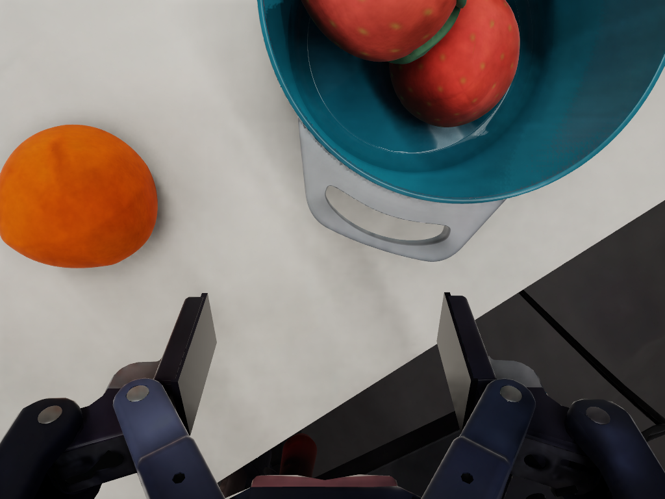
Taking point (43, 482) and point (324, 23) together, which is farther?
point (324, 23)

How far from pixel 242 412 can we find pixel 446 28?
192 mm

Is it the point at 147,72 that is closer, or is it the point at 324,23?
the point at 324,23

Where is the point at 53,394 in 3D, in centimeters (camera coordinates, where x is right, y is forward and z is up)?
(-13.5, 23.7, -7.0)

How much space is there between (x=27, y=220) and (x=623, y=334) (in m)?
1.198

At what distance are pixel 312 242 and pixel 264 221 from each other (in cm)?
2.3

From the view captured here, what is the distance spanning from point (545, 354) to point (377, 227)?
1.003 metres

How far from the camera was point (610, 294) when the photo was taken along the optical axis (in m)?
1.061

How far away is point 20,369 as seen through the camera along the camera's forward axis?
0.765 feet

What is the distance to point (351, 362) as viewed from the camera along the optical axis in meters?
0.239

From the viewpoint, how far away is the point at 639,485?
9.8 centimetres

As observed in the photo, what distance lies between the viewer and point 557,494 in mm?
113

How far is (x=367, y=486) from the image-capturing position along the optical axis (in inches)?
4.02

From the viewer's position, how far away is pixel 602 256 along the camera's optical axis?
3.413 feet

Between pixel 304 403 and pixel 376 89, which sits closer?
pixel 376 89

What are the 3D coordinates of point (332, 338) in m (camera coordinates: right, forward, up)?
(0.000, 0.236, -0.043)

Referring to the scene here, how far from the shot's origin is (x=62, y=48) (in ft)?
0.664
